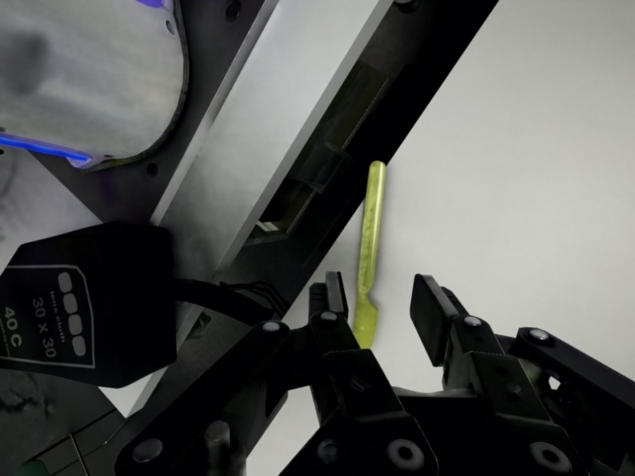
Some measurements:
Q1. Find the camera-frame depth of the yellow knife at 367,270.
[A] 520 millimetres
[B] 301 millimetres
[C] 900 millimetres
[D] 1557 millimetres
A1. B

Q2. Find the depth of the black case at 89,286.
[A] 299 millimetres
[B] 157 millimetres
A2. A

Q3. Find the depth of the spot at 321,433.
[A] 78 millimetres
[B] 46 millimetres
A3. A

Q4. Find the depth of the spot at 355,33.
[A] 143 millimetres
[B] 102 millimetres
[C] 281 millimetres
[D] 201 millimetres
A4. C

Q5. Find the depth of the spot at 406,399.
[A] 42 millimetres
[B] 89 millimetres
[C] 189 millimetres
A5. B

